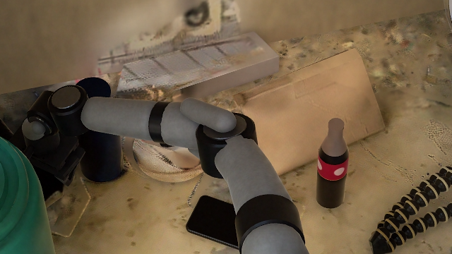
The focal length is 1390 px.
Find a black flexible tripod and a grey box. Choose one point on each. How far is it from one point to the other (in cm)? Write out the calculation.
Black flexible tripod: pixel (388, 243), depth: about 232.9 cm
Grey box: pixel (220, 67), depth: about 252.6 cm
Gap across the image: about 41.4 cm
Depth gap = 252.6 - 232.9 = 19.7 cm
Straight-line distance = sqrt(gap across the image^2 + depth gap^2) = sqrt(41.4^2 + 19.7^2) = 45.8 cm
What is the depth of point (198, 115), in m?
2.038
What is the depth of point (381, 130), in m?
2.493
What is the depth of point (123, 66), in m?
2.530
